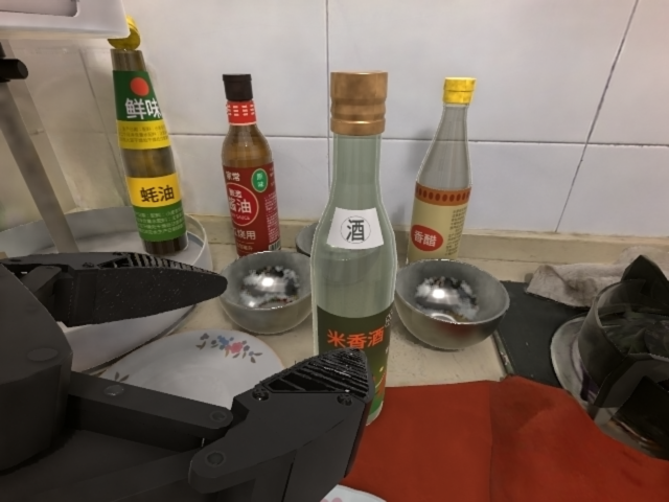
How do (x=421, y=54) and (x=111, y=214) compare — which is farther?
(x=111, y=214)

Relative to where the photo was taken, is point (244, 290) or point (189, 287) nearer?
point (189, 287)

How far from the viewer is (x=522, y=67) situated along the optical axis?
0.391 m

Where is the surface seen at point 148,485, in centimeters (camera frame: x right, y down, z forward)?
(-3.5, 4.5, 6.6)

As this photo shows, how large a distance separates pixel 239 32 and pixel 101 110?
0.231 meters

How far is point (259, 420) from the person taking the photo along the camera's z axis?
8.4 centimetres

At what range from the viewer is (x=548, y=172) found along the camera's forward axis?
0.444 metres

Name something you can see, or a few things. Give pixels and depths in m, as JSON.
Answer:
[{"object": "red label soy sauce bottle", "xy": [249, 162], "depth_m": 0.390}, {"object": "green label liquor bottle", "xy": [363, 226], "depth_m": 0.190}, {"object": "green yellow oyster sauce bottle", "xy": [148, 180], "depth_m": 0.418}, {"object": "black pan support", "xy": [631, 393], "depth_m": 0.251}, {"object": "clear vinegar bottle", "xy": [452, 166], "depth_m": 0.365}, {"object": "steel bowl", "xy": [471, 302], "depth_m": 0.383}]

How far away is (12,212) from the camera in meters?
0.472

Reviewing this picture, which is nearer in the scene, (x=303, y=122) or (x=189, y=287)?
(x=189, y=287)

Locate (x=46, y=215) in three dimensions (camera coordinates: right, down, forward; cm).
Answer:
(-30.1, -3.7, 35.9)

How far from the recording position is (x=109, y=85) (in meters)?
0.459

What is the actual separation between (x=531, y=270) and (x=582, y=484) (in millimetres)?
313

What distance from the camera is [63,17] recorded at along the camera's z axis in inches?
9.29

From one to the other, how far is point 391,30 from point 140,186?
34.8 cm

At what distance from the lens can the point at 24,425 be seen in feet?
0.205

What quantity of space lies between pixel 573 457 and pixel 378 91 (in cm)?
25.5

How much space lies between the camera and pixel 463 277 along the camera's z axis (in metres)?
0.393
